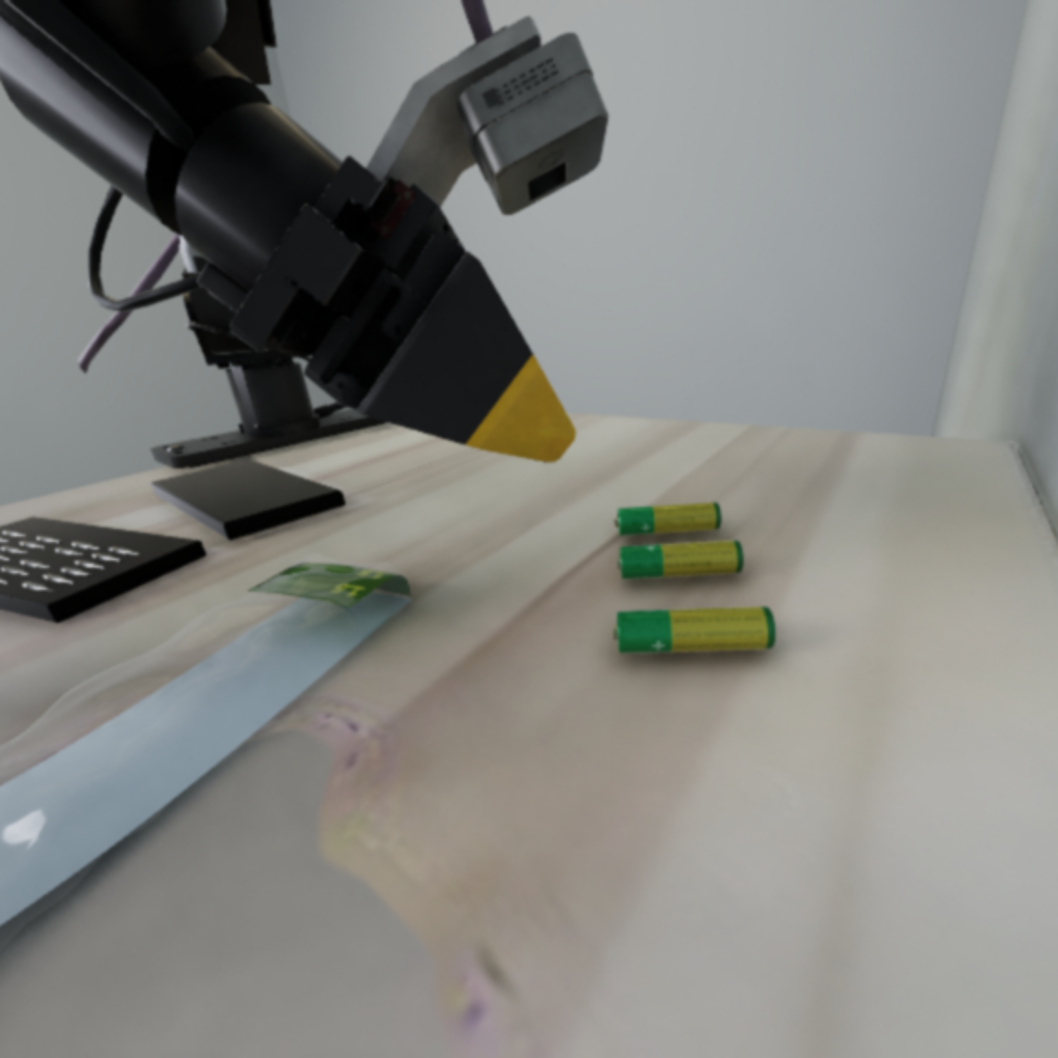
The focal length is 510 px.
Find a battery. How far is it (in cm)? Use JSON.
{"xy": [630, 518], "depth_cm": 24.3}
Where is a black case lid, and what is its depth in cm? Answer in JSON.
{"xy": [261, 507], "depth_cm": 29.0}
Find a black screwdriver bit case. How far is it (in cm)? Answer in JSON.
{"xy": [54, 574], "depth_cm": 22.9}
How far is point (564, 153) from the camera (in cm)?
16.8
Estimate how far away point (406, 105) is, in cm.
15.3
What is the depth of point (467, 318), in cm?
15.7
